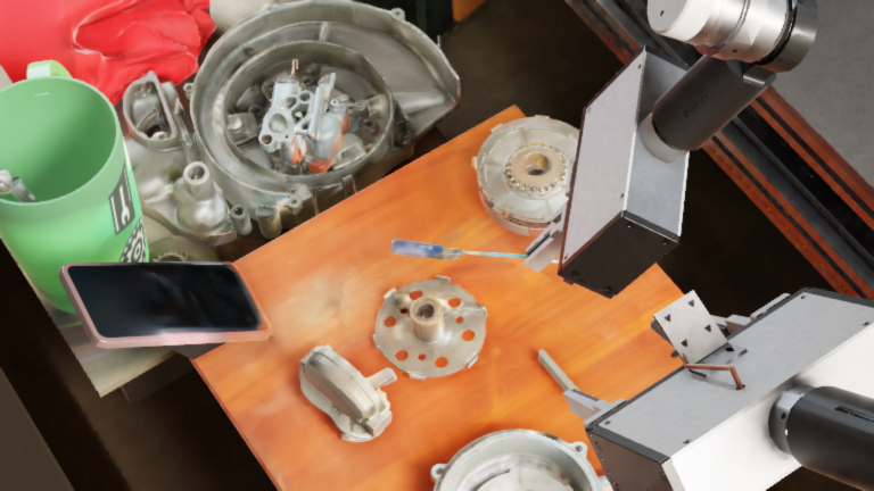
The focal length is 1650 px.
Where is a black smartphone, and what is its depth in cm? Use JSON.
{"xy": [135, 297], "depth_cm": 123.5}
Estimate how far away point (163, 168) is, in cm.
143.3
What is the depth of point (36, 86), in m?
1.305
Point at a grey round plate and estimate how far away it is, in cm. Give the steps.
Pixel: (428, 334)
Endpoints: (375, 344), (486, 312)
Size in the image = √((486 − 375)² + (344 − 312)²) = 116 px
Actual size ≈ 9.1 cm
Depth = focal length × actual size / size in the image = 1650 × 9.1 / 116 = 129.4 cm
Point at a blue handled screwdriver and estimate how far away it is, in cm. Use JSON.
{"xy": [405, 250], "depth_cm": 123.4}
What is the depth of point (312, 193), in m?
1.400
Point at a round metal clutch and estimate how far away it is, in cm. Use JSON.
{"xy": [550, 205], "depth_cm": 131.3}
